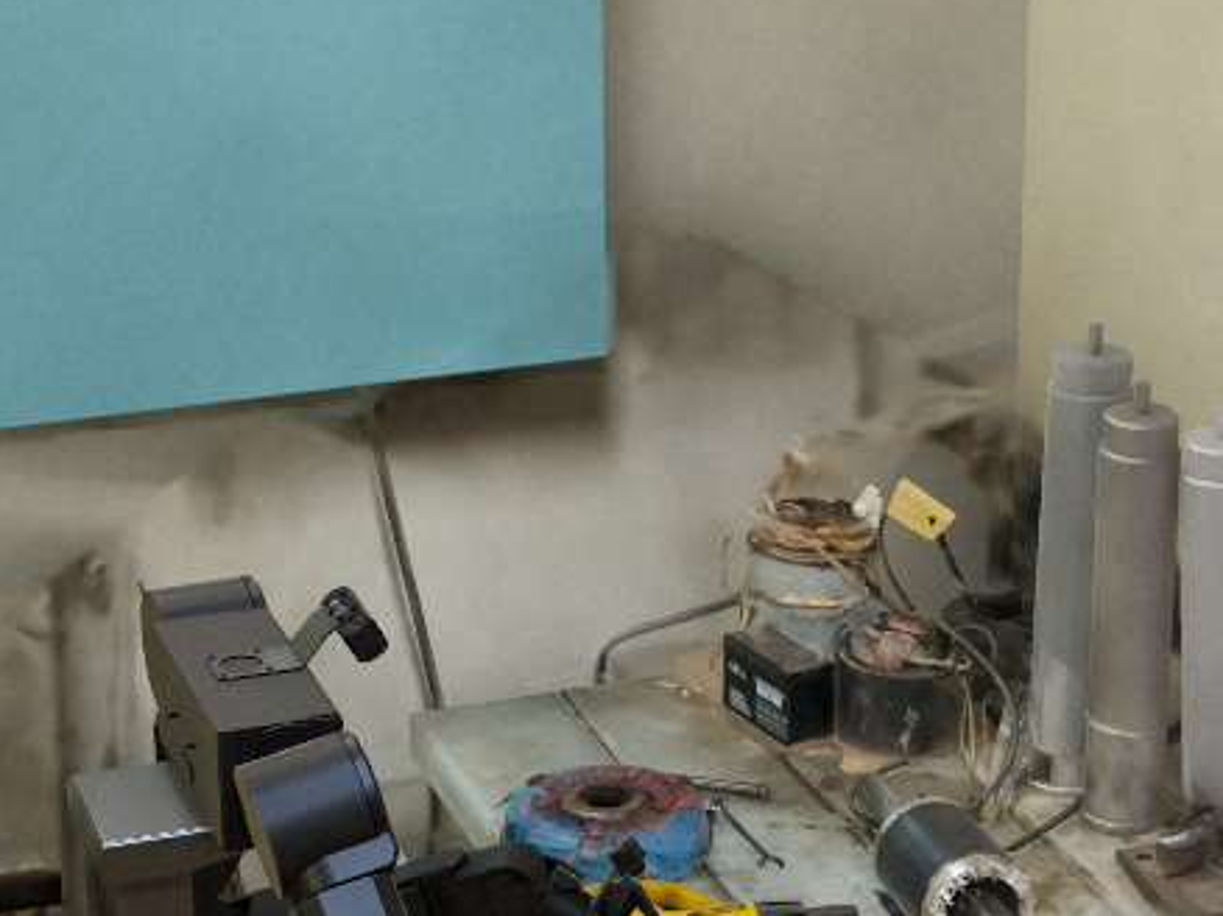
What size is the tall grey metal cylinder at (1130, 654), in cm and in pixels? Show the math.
True size ≈ 52.3 cm
Opposite edges: (1122, 834), (1143, 380)
Size in the image = √((1143 − 1122)² + (834 − 380)²) = 454 px
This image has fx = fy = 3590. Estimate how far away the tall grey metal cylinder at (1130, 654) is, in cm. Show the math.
Depth = focal length × true size ÷ size in the image = 3590 × 52.3 ÷ 454 = 413.6 cm
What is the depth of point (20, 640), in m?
4.702
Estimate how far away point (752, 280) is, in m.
4.917
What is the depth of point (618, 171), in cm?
478.9
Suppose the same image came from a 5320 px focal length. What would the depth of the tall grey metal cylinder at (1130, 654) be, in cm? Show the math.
Depth = focal length × true size ÷ size in the image = 5320 × 52.3 ÷ 454 = 612.9 cm
